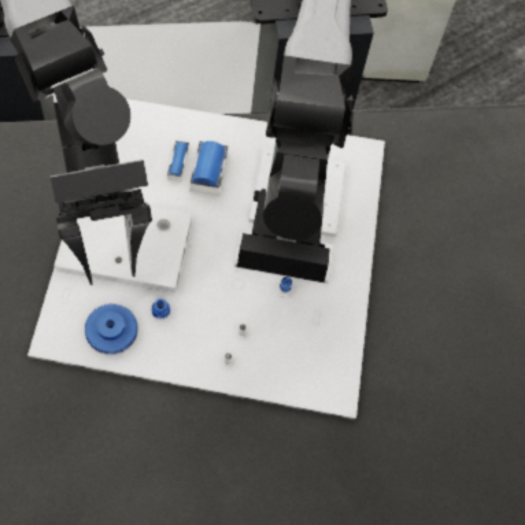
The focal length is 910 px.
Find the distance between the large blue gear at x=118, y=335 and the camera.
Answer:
1.058 m
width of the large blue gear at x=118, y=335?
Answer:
0.062 m
